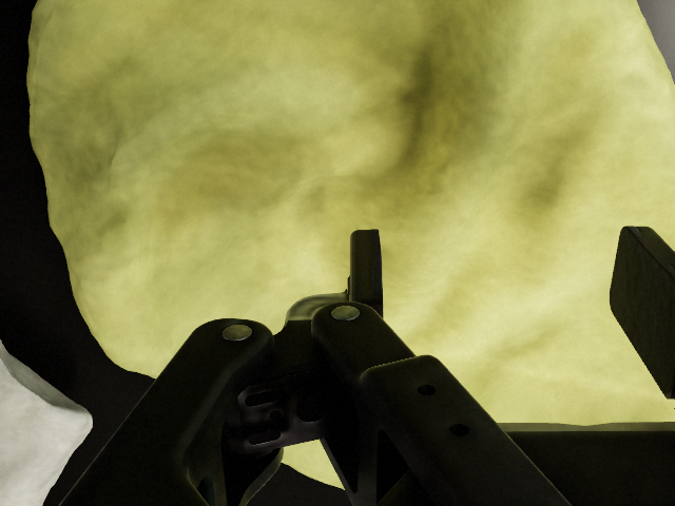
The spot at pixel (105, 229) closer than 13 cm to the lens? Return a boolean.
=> False
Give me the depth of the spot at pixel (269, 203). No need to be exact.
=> About 18 cm
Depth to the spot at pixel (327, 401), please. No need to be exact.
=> About 13 cm
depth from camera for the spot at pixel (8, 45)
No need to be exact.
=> About 21 cm
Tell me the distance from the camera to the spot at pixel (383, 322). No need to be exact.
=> About 12 cm
